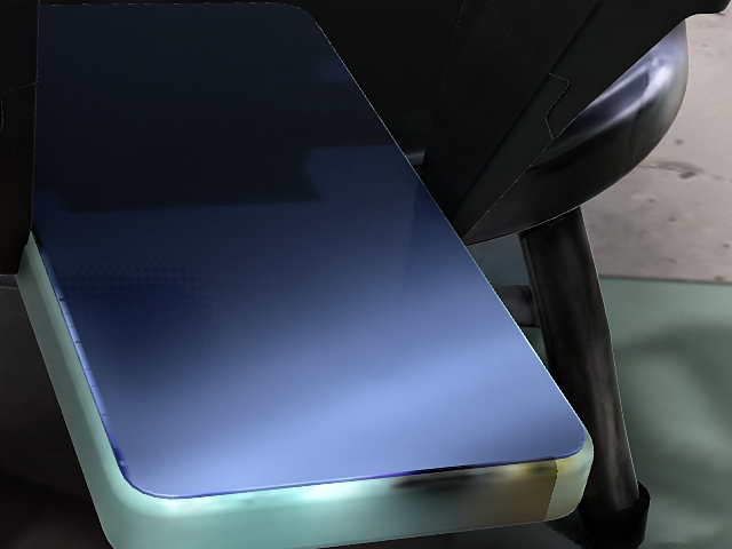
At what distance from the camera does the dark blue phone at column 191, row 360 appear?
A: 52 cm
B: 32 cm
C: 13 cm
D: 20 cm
B

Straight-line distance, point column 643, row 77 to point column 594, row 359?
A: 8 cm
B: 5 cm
A

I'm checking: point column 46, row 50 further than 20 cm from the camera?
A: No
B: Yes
B

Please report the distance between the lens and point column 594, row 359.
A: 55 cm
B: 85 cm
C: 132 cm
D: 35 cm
A

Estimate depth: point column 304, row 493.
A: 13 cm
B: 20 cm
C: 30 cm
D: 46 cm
C

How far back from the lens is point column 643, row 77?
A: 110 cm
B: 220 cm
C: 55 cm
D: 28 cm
C

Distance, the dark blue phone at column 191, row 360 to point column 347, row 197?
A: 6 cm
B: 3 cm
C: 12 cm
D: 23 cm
A

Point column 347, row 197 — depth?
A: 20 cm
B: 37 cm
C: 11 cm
B

